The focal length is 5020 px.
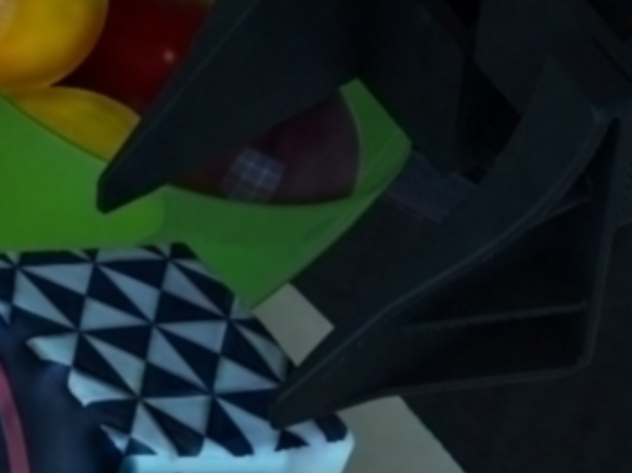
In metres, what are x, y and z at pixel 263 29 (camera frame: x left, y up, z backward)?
(0.013, 0.050, -1.224)

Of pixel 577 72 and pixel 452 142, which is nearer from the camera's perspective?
pixel 577 72

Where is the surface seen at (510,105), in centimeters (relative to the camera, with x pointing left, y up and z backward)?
(-4.8, 3.3, -124.5)

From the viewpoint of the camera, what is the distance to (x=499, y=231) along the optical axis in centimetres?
116.6

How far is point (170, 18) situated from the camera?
1355 millimetres

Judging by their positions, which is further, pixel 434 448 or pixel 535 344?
pixel 434 448

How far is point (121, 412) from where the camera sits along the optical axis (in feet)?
3.900

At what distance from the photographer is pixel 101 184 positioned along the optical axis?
1.230m

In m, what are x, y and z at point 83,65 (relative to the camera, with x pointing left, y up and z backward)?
(0.062, 0.046, -1.344)

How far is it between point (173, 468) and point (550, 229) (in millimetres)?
106

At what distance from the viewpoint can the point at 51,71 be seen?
131.8 centimetres

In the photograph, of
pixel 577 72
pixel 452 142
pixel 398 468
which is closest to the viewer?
pixel 577 72

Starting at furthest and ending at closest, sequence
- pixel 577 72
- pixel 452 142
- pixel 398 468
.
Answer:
pixel 398 468 → pixel 452 142 → pixel 577 72

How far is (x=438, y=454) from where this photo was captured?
4.594 feet

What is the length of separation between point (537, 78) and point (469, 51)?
3.4 cm

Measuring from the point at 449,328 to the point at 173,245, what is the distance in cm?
9.3

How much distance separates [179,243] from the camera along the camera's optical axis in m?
1.267

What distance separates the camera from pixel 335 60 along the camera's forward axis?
125.8 centimetres

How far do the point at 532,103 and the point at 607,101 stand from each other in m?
0.024

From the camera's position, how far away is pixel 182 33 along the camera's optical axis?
135.3cm

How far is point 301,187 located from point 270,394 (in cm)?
9.4

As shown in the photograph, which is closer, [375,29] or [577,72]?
[577,72]

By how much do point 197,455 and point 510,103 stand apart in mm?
113
